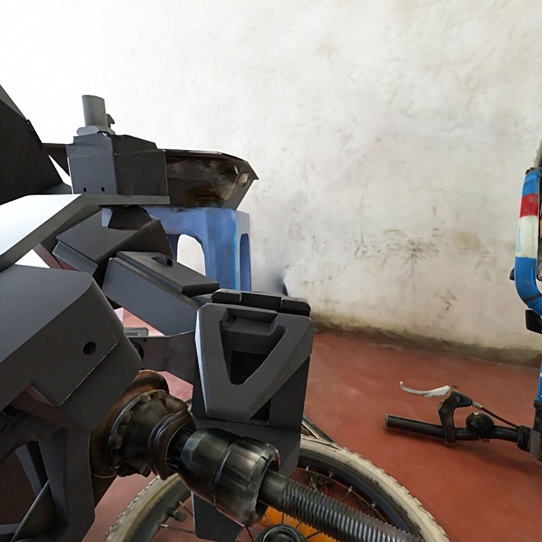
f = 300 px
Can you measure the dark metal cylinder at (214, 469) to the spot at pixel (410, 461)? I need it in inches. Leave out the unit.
20.8
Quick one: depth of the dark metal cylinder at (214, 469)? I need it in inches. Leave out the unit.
3.8
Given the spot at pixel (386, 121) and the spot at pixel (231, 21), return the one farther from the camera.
spot at pixel (231, 21)
